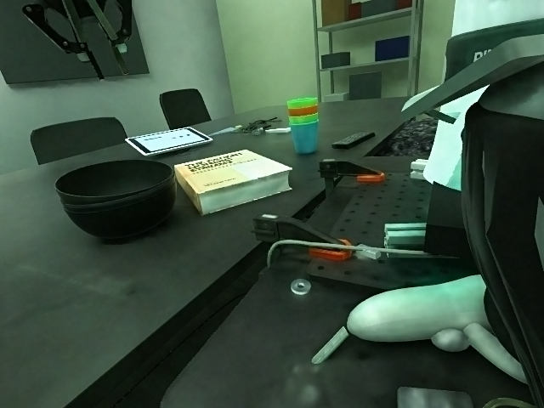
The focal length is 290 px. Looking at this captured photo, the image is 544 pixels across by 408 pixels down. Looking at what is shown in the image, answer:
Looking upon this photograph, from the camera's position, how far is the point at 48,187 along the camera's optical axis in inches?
32.40

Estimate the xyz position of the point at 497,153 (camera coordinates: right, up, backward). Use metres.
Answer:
(0.084, 0.019, -0.109)

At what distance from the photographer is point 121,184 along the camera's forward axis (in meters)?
0.549

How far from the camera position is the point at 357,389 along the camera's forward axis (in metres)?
0.175

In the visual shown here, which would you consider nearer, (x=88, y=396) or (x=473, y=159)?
(x=473, y=159)

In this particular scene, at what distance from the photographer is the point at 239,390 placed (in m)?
0.184

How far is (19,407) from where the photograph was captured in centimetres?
22.2

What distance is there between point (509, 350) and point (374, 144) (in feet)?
2.341

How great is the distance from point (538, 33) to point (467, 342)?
0.754ft

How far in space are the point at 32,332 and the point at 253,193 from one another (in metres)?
0.356

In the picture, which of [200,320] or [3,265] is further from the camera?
[200,320]

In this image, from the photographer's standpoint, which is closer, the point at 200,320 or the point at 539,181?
the point at 539,181

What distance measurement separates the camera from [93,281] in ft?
1.196

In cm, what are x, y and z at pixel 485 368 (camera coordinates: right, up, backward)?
(12.9, -9.9, -17.6)

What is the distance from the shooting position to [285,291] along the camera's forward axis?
0.266 m

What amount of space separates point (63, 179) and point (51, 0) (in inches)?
9.68

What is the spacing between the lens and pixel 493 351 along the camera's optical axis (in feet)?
0.542
